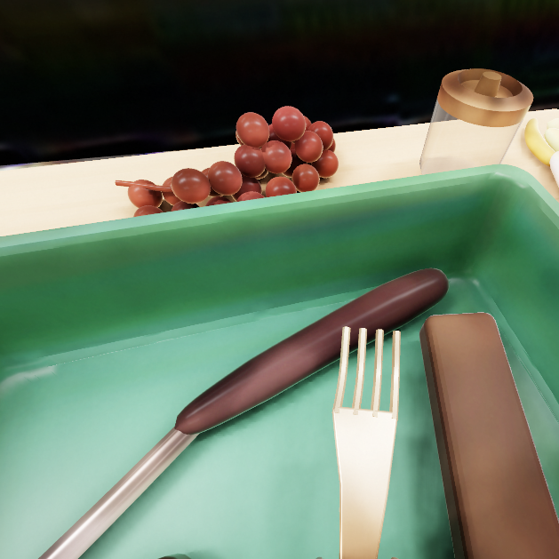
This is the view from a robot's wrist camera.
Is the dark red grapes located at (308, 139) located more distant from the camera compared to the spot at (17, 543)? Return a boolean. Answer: True
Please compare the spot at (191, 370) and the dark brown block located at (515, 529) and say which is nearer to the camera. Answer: The dark brown block located at (515, 529)
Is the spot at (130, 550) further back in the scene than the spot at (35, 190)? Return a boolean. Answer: False
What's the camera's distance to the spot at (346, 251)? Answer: 178 millimeters
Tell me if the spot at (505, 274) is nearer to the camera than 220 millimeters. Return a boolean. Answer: True
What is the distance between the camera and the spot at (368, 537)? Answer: 80 millimeters
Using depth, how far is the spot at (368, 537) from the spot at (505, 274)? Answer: 162 millimeters
